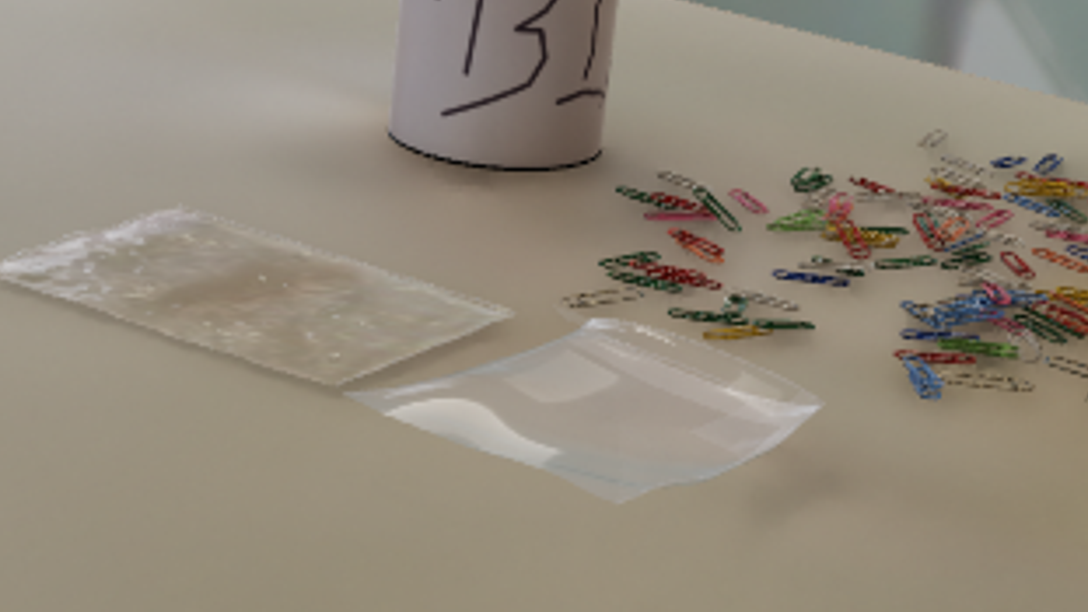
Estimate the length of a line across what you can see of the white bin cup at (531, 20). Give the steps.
Actual span ~ 8.1 cm
Edge pixels: (399, 6), (615, 30)
Span in pixels = sqrt((615 - 399)**2 + (30 - 6)**2) = 217 px
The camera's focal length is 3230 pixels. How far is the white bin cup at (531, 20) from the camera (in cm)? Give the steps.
Depth = focal length * actual span / span in pixels = 3230 * 8.1 / 217 = 120.6 cm
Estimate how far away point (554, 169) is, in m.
1.21
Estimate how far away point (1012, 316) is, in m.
1.09
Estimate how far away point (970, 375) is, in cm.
102.6
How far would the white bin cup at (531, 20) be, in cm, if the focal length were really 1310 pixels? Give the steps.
Depth = focal length * actual span / span in pixels = 1310 * 8.1 / 217 = 48.9 cm
